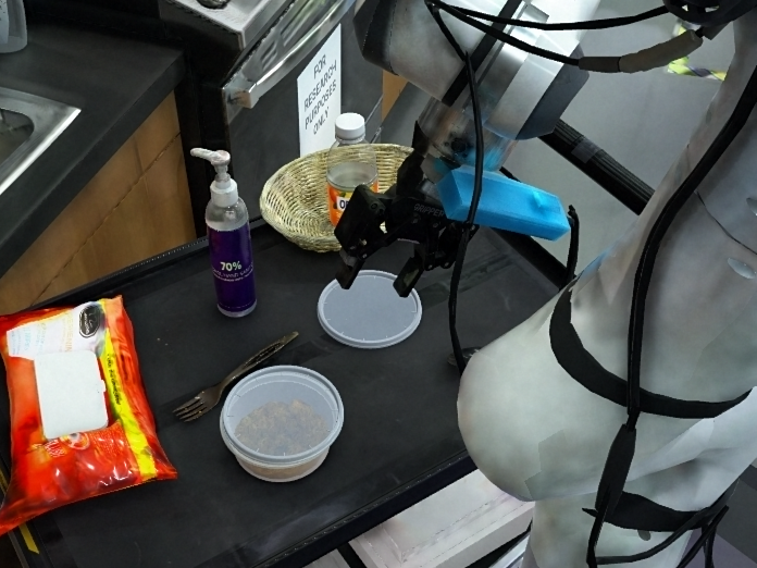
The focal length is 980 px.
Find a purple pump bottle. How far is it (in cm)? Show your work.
Location: (223, 256)
Endpoints: (211, 259), (252, 254)
Apparent size = √((252 - 211)² + (259 - 254)²) = 41 px
Physical size ≈ 4.4 cm
Depth = focal length × physical size / apparent size = 980 × 4.4 / 41 = 105.2 cm
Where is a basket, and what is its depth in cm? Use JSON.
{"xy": [322, 224], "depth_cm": 121.9}
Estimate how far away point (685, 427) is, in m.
0.520
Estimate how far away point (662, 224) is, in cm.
44.7
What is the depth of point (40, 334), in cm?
103.7
